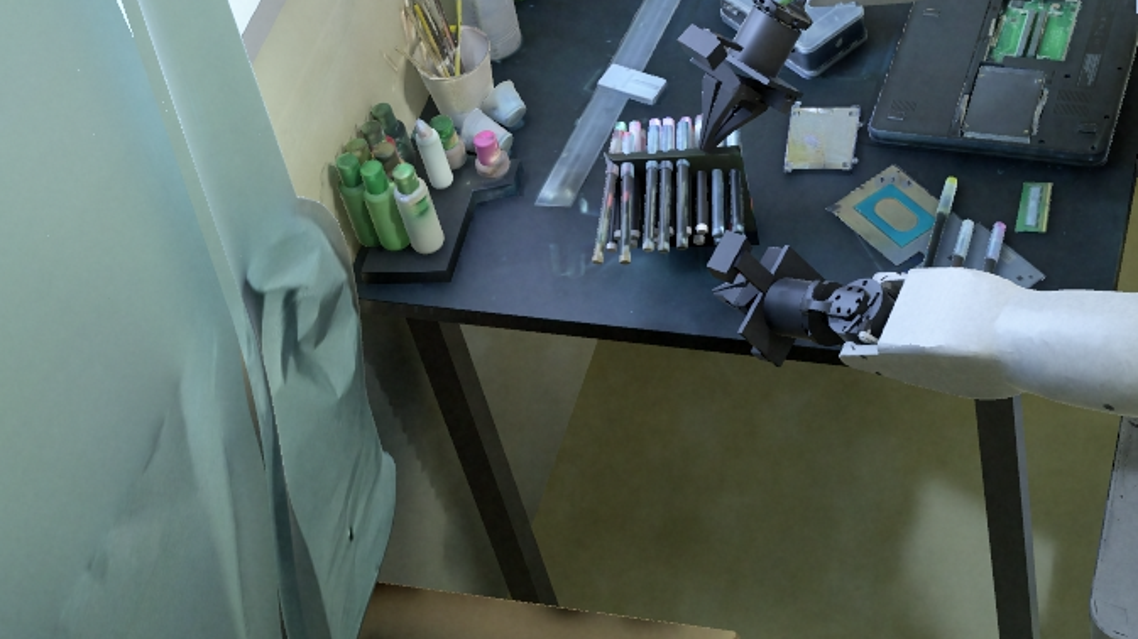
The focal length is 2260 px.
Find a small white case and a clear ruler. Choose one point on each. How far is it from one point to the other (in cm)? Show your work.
Small white case: pixel (643, 93), depth: about 257.7 cm
Clear ruler: pixel (587, 134), depth: about 256.3 cm
Offset in the image plane: about 7.9 cm
Depth offset = 257.7 - 256.3 = 1.4 cm
Total distance = sqrt(offset in the image plane^2 + depth offset^2) = sqrt(7.9^2 + 1.4^2) = 8.0 cm
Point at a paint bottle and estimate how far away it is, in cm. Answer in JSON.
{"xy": [357, 186], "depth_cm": 242.9}
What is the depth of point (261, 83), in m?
2.274
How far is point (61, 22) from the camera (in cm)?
185.4
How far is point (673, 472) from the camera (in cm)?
315.4
